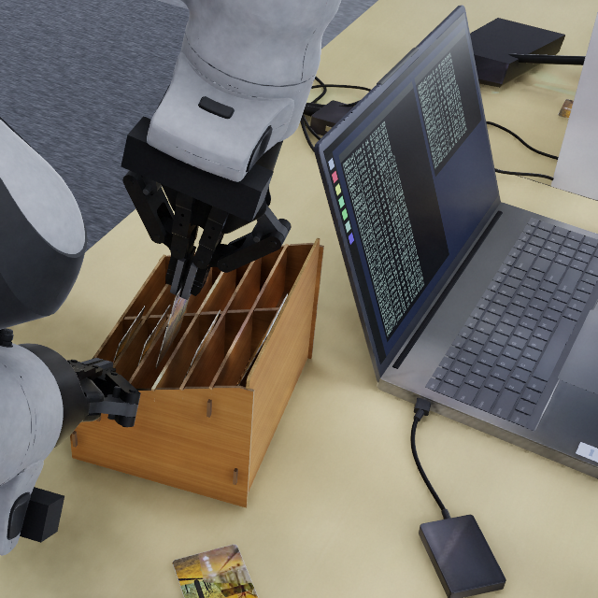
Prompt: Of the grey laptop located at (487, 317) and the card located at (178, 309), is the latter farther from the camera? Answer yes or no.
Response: no

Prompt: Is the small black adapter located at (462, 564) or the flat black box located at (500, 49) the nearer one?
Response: the small black adapter

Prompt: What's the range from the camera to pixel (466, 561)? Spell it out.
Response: eight hundred thirty-one millimetres

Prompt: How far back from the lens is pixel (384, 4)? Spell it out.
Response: one thousand six hundred seventy-three millimetres

